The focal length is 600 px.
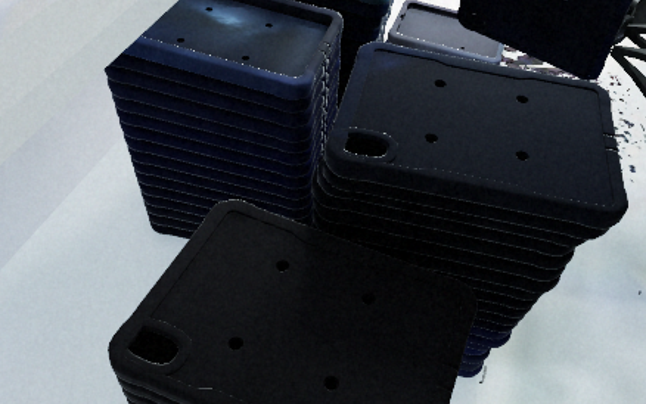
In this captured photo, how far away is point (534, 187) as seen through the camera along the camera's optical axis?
0.39 meters

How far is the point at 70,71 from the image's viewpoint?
29.0 centimetres

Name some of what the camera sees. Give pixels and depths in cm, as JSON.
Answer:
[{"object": "phone case", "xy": [506, 5], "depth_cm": 73.6}, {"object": "stacked dark containers", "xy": [146, 145], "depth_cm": 64.3}]

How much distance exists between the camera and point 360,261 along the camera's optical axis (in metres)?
0.43

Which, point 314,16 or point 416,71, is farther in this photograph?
point 314,16

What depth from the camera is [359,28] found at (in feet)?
2.16

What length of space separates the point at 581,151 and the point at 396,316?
176 mm

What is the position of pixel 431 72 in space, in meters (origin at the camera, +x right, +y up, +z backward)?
(0.086, 0.102, -0.467)

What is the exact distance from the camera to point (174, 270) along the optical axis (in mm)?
416

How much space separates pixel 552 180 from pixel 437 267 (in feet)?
0.42

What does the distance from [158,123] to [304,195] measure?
0.539 ft

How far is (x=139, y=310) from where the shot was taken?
39.5 cm

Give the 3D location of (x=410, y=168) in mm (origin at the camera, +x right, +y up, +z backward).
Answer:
(58, 22, -393)

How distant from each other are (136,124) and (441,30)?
663 mm

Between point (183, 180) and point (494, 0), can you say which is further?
point (494, 0)

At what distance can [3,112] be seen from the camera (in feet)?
0.85

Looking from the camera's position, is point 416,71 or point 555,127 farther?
point 416,71

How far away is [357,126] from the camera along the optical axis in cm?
42.1
